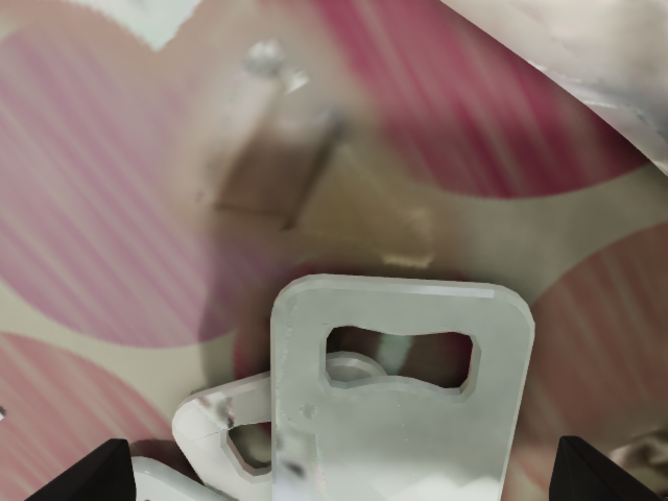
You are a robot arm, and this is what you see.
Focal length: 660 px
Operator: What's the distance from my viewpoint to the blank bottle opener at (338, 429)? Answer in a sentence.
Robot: The depth is 13.3 cm.
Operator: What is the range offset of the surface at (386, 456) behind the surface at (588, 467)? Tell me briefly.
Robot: Around 3.9 cm deeper.
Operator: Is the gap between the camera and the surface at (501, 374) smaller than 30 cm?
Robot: yes
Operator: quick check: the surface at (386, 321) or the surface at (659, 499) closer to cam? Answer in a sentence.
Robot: The surface at (659, 499) is nearer the lens.
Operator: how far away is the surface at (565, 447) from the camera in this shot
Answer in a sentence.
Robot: Its depth is about 10.7 cm.
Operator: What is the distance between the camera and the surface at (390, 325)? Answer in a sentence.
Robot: The surface at (390, 325) sits about 12.1 cm away.
